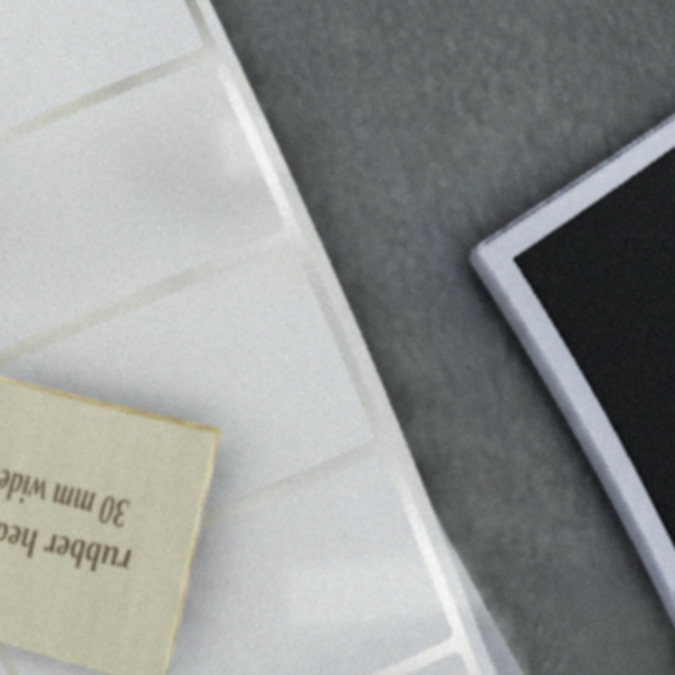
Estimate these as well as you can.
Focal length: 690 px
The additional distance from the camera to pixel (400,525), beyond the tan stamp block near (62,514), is 3.2 centimeters.
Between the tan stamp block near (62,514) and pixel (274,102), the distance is 10.6 centimeters.
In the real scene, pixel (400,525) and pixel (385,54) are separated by 11.5 centimeters, point to point.
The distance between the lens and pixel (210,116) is 15.3 centimeters.
